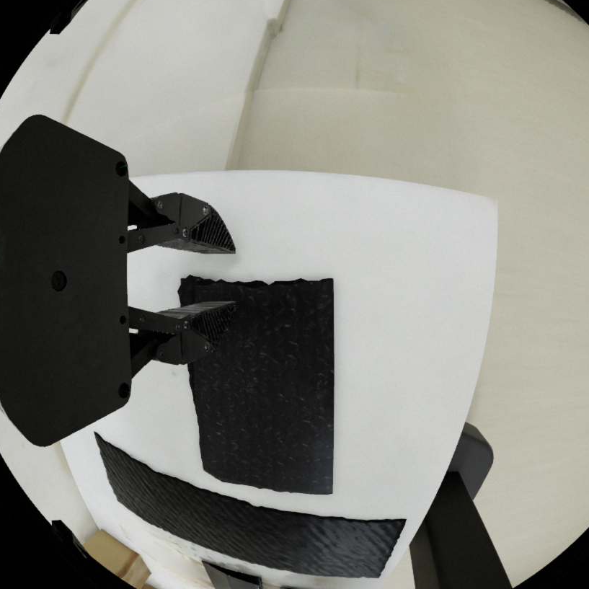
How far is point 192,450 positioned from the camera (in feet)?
0.821

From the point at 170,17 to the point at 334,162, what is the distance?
0.739 m

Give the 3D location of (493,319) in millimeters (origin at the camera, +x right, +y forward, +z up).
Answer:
(736, 808, -107)

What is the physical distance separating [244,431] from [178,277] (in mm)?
155

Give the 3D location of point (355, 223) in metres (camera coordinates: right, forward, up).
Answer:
(0.047, 0.201, 0.056)

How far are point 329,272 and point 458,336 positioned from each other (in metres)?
0.118

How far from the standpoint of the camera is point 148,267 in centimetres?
24.4

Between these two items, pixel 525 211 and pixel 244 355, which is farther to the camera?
pixel 525 211

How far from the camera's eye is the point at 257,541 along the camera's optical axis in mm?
242

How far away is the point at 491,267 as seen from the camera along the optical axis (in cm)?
17.9

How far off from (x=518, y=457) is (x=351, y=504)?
50.34 inches

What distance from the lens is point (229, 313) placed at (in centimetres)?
18.2

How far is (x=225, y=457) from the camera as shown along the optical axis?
0.763 feet

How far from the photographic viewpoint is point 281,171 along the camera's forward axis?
210 millimetres

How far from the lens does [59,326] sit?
4.9 cm

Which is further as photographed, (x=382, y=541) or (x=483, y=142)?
(x=483, y=142)
